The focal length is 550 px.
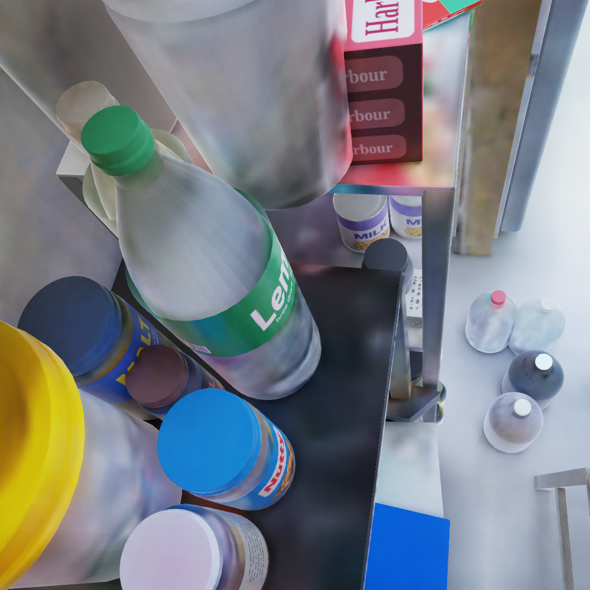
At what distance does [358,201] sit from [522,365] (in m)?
0.989

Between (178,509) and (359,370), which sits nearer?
(178,509)

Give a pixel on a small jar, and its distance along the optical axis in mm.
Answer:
[215, 431], 373 mm

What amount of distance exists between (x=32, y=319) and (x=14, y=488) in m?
0.161

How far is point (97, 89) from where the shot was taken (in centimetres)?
32.1

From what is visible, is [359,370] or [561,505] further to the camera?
[561,505]

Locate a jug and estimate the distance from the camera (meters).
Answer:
(497,423), 1.495 meters

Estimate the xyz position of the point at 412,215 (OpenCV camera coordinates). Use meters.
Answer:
(0.161, -0.109, 0.753)

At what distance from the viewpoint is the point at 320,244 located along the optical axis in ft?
2.755

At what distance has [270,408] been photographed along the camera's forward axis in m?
0.507

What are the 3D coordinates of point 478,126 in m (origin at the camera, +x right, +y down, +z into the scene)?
(0.468, -0.430, 1.408)

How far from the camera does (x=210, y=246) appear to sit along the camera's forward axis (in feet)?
0.999

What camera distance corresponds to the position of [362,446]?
18.73 inches

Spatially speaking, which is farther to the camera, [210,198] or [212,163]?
[212,163]

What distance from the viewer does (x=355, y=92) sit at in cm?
36.5

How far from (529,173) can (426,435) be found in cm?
105.0

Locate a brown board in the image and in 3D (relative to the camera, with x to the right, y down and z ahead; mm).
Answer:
(495, 48), at (438, -537, 1203)

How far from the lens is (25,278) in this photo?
1.605 feet

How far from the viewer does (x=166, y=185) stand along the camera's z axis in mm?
280

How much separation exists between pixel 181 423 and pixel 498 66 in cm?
117.9
